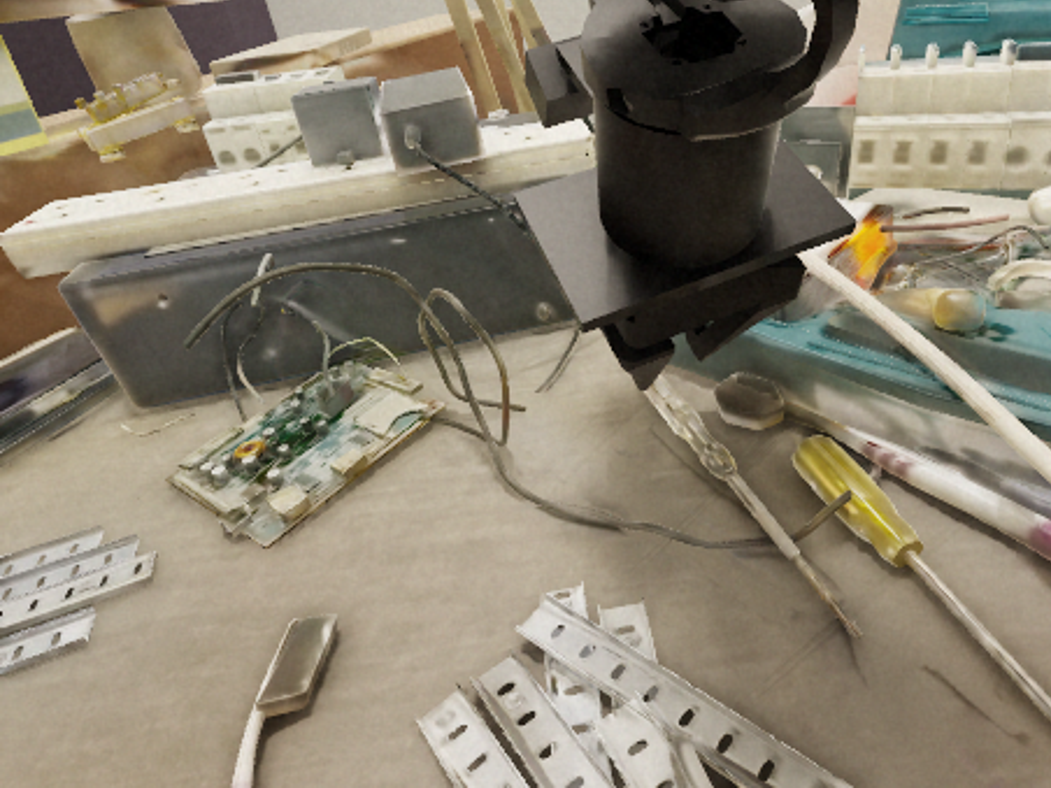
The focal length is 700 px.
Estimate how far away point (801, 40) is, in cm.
19.0
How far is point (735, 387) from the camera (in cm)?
34.2
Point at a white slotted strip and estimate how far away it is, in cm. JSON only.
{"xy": [77, 631], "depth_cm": 27.4}
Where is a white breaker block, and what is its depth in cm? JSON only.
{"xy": [1038, 133], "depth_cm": 35.5}
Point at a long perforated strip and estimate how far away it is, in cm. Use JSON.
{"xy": [512, 707], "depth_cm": 21.9}
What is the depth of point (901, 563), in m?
0.252
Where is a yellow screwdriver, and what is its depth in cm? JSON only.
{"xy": [814, 470], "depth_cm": 28.2}
